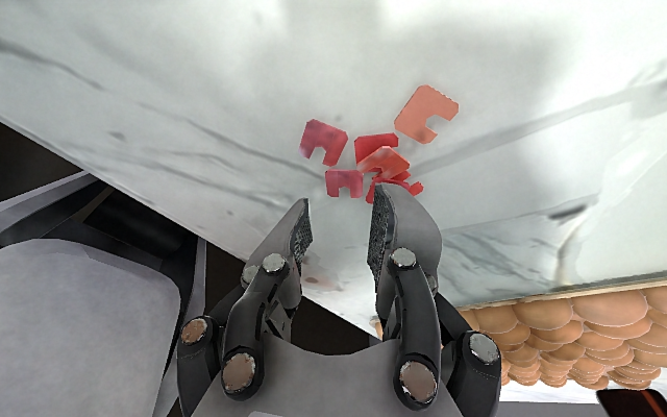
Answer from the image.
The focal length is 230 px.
> how far till the fingertips are even with the salmon bread tag @ (423, 98)
Use centimetres.
1.6 centimeters
> Could you estimate how far the baking tray @ (573, 294) is from the fingertips of the gripper?
(A) 24.6 centimeters
(B) 13.8 centimeters
(C) 7.8 centimeters
A
> Pixel (36, 201) or pixel (101, 258): which one is nearer the fingertips?
(A) pixel (36, 201)
(B) pixel (101, 258)
B
> Project the fingertip-to-pixel (50, 191) vector onto the approach axis: how long is it?
(A) 2.0 centimeters
(B) 4.3 centimeters
(C) 9.3 centimeters
(D) 0.9 centimeters
C
> Does reaching the salmon bread tag @ (423, 98) mean moving the hand left or right?
(A) right
(B) left
A
